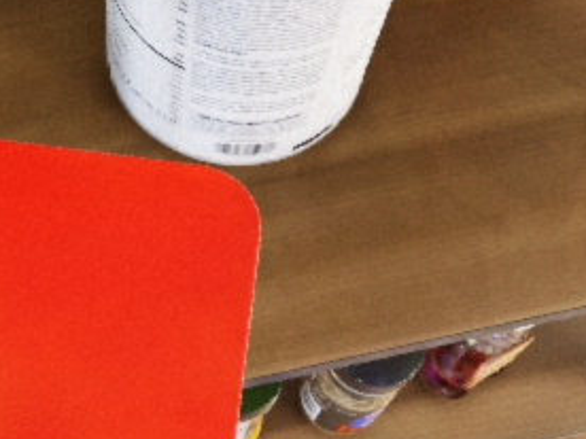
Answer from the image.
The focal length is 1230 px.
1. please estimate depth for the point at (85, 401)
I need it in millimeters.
Approx. 140 mm
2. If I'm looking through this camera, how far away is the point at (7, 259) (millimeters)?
Approx. 145 mm
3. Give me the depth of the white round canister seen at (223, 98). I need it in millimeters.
Approx. 425 mm
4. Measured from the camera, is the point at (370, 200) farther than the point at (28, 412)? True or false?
True
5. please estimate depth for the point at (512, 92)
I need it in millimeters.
Approx. 500 mm
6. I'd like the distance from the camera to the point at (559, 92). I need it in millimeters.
Approx. 502 mm
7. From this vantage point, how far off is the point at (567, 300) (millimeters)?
Approx. 470 mm
